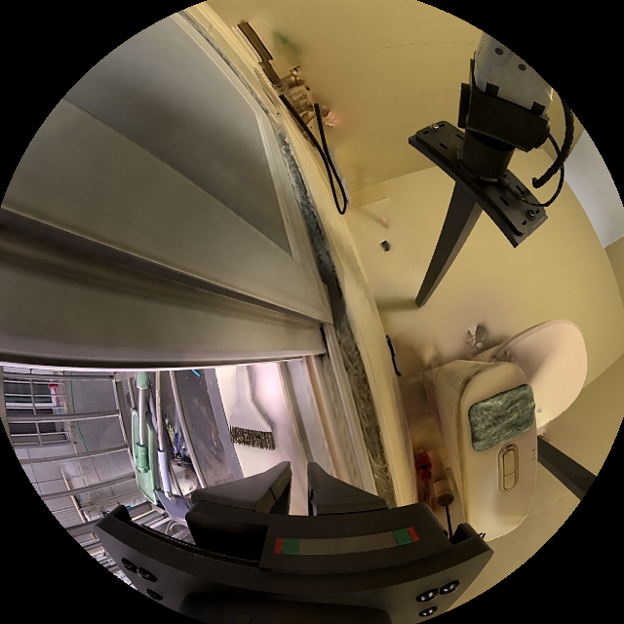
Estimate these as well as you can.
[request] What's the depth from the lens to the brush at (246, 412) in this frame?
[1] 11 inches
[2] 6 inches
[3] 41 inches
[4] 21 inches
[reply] [1] 11 inches
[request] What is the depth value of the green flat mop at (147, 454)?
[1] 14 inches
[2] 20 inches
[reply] [1] 14 inches
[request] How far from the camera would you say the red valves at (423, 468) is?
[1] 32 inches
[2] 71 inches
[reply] [1] 32 inches
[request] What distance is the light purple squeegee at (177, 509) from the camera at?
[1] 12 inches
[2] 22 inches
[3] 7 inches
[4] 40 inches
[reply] [1] 12 inches
